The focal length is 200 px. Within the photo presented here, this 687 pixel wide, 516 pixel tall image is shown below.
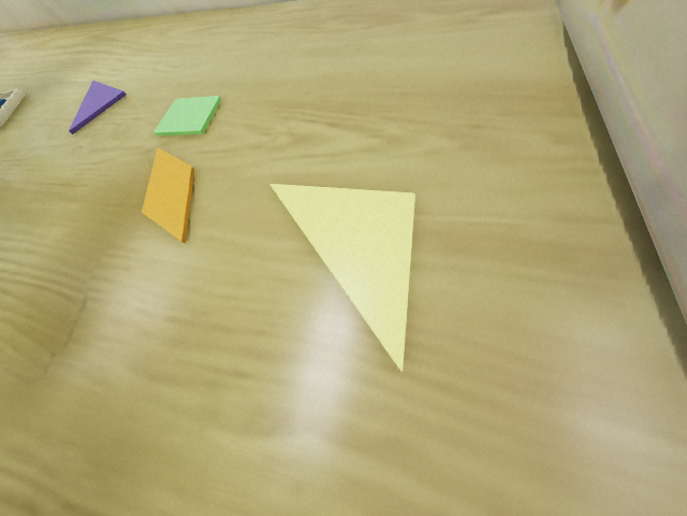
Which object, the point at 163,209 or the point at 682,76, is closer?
the point at 682,76

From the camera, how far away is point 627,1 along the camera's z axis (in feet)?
0.31

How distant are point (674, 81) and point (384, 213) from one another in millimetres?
110

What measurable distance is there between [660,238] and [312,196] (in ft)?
0.52

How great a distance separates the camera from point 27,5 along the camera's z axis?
0.28 metres

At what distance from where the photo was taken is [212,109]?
16.0 cm

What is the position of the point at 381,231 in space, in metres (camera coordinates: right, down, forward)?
(0.019, -0.013, 0.100)

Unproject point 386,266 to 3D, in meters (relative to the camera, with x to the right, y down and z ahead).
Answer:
(0.020, 0.004, 0.093)

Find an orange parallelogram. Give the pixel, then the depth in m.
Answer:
(159, 201), 0.127 m

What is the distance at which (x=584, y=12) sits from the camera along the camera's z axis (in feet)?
0.45

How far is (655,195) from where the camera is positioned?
0.09m

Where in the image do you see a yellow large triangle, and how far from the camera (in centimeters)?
(381, 242), 9.8 centimeters

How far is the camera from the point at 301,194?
4.55 inches

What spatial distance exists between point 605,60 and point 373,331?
20.6 centimetres

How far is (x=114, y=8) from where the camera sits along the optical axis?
0.882ft

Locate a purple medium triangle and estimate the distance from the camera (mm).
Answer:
(93,98), 192 mm

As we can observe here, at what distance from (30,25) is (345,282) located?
2.072 ft

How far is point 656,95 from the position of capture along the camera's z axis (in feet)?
0.26

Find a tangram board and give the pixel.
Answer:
[13, 96]

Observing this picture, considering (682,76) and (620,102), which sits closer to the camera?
(682,76)

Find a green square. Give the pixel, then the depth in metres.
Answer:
[177,117], 0.161 metres
